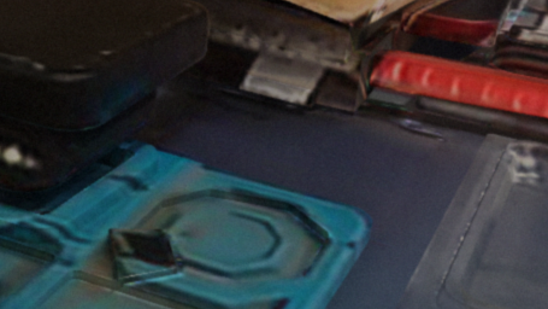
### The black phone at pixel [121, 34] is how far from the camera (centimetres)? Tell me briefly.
Maybe 20.3 centimeters.

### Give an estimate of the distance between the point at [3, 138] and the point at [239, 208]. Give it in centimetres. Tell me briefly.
About 5.4 centimeters, straight-line.

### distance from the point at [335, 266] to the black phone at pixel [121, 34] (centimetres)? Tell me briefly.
~6.8 centimeters

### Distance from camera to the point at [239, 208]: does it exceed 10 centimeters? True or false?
true

